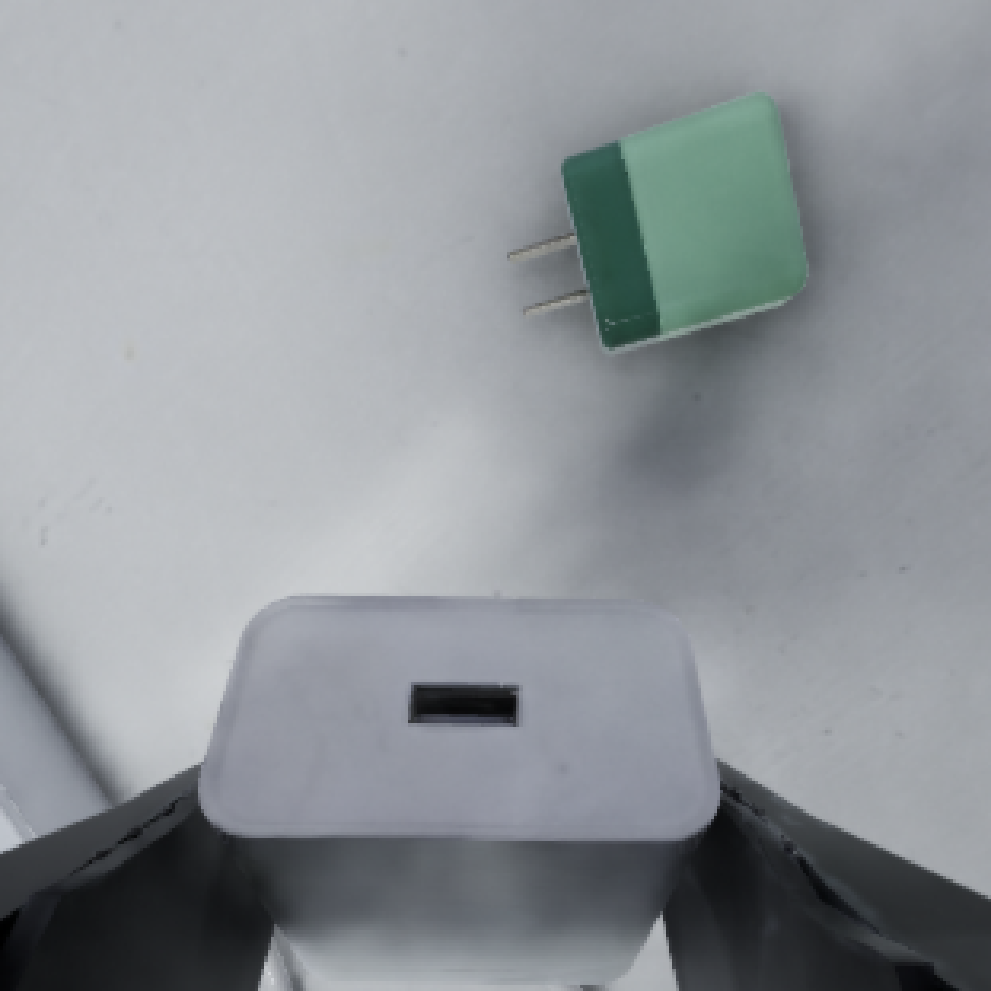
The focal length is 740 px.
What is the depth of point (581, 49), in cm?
17.5
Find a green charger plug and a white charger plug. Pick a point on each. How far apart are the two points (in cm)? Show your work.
Green charger plug: pixel (715, 189), depth ≈ 15.3 cm
White charger plug: pixel (438, 766), depth ≈ 7.9 cm
Offset in the image plane ≈ 11.2 cm
Depth offset = 15.3 - 7.9 = 7.4 cm
Straight-line distance = sqrt(offset in the image plane^2 + depth offset^2) = sqrt(11.2^2 + 7.4^2) = 13.4 cm
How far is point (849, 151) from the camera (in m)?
0.172
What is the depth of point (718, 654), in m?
0.201
